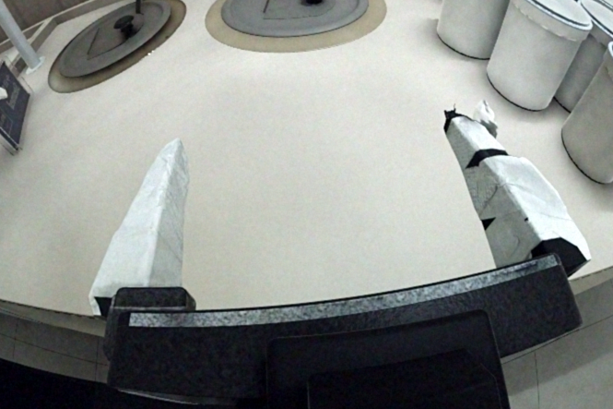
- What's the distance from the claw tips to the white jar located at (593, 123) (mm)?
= 335
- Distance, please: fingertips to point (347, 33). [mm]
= 353
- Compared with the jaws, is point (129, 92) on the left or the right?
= left
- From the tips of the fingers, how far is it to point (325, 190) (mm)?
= 169
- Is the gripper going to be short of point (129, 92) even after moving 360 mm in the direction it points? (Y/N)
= N
